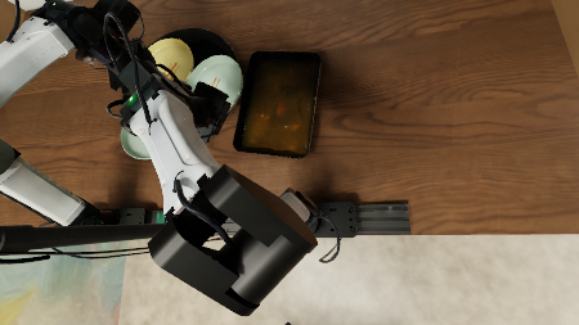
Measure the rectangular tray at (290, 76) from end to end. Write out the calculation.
Real size ≈ 26.4 cm
Edge pixels: (270, 155), (284, 51)
Size in pixels = √((284 - 270)² + (155 - 51)²) = 105 px
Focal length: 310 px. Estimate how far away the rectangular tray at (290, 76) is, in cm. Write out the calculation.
Depth = focal length × real size / size in pixels = 310 × 26.4 / 105 = 77.9 cm
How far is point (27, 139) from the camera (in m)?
0.979
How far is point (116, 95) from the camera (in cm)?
93.3
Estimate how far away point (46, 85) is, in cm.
102.4
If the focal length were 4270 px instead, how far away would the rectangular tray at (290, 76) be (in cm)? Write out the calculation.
Depth = focal length × real size / size in pixels = 4270 × 26.4 / 105 = 1073.6 cm
